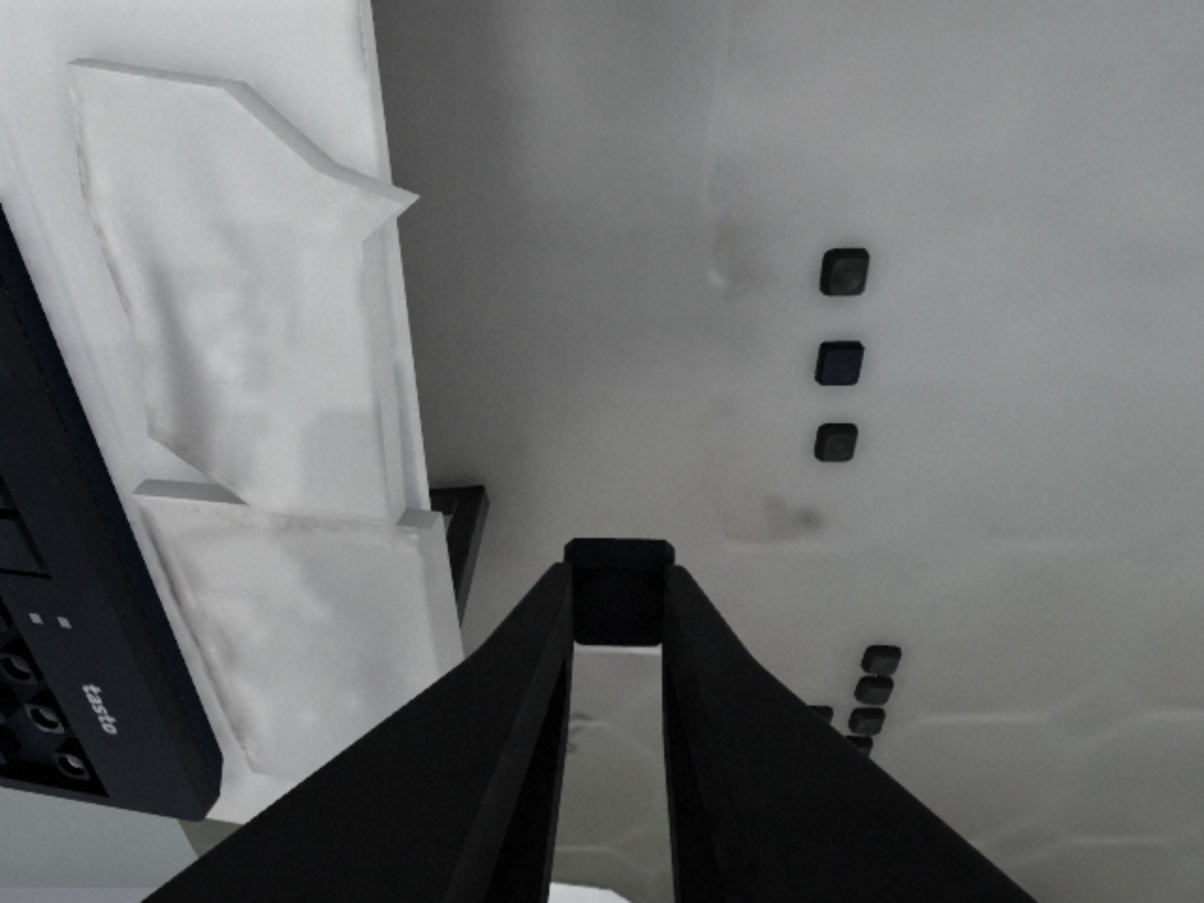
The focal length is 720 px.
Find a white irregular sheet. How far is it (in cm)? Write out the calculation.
Pixel: (249, 362)
Edges: (227, 488), (244, 82)
Span in the image = √((244 - 227)² + (488 - 82)²) = 406 px
True span ≈ 7.9 cm
Distance from the camera = focal length · true span / span in the image = 720 · 7.9 / 406 = 14.0 cm
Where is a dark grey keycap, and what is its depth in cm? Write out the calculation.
Pixel: (836, 264)
Edges: (820, 272), (868, 272)
Span in the image = 868 - 820 = 48 px
True span ≈ 1.8 cm
Distance from the camera = focal length · true span / span in the image = 720 · 1.8 / 48 = 27.0 cm
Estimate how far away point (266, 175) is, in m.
0.116
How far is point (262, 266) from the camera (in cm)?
12.5
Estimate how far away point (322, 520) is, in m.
0.152
